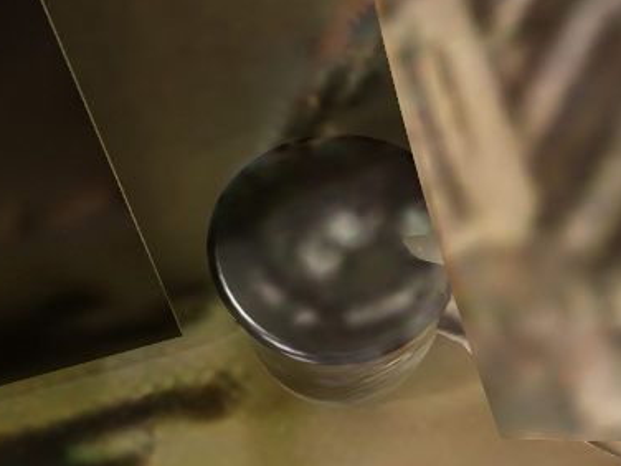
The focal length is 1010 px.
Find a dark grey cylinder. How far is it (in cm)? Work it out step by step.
Pixel: (322, 273)
Endpoints: (223, 302), (407, 249)
Apparent size = sqrt((407 - 223)^2 + (302 - 249)^2) = 191 px
Real size: about 3.2 cm
Distance = focal length * real size / apparent size = 1010 * 3.2 / 191 = 16.9 cm
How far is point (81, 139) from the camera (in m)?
0.134
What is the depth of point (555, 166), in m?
0.121
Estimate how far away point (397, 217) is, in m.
0.172
